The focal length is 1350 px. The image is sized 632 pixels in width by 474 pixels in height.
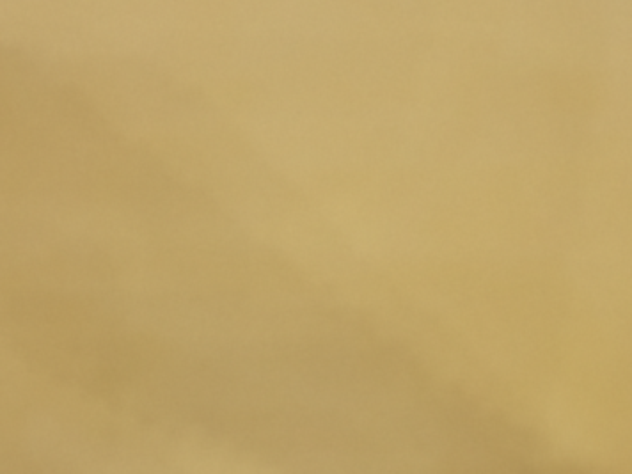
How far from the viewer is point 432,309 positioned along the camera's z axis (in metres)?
0.082

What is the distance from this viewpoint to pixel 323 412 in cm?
8.5

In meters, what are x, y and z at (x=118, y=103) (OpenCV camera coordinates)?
(-0.011, -0.007, 0.075)

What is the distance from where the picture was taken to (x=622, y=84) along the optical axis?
0.075 m

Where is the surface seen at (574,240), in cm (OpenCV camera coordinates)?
(1.5, 0.0, 8.0)

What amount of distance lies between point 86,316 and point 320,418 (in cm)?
1.6

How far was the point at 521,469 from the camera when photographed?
8.7 centimetres

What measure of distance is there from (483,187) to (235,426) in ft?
0.073

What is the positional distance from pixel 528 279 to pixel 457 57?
0.048 ft

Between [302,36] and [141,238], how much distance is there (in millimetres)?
16

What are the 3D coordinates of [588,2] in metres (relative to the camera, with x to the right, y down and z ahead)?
(0.015, -0.013, 0.073)

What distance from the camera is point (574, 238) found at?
80 millimetres

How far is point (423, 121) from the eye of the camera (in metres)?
0.076

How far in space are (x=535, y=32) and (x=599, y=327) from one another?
19mm

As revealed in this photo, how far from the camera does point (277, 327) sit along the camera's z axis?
8.2 centimetres

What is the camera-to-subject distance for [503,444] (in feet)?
0.283

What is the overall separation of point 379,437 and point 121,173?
2.4cm

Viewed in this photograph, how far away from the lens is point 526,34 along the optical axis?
2.91 inches
